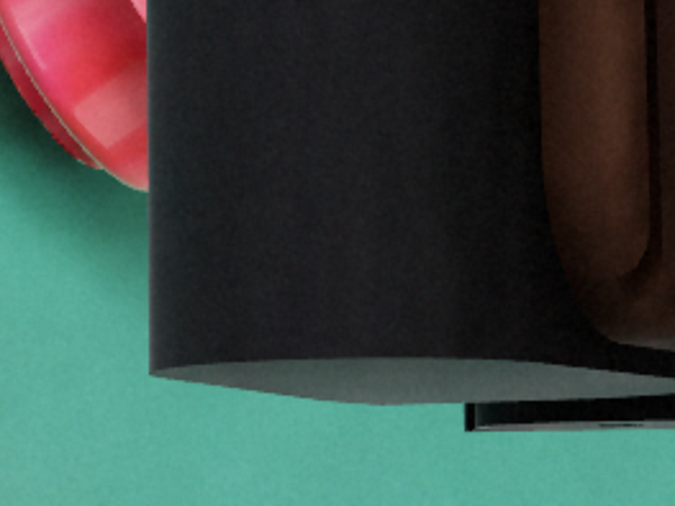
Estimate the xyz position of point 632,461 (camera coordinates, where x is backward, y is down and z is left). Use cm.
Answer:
(-28.3, 3.2, -4.5)

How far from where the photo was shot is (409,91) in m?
0.047

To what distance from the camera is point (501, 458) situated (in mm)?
269

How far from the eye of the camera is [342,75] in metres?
0.047

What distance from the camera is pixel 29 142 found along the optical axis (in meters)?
0.239

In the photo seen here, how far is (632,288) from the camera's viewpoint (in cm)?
5.0

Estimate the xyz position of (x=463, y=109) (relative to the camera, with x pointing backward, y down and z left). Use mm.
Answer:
(-47, -4, -3)

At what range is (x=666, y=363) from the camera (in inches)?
2.21

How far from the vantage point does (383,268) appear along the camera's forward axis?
46 mm

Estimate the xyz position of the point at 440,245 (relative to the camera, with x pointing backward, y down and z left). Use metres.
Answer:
(-0.047, 0.000, -0.003)

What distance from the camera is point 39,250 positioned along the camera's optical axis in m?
0.236

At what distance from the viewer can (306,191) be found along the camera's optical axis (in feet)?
0.152
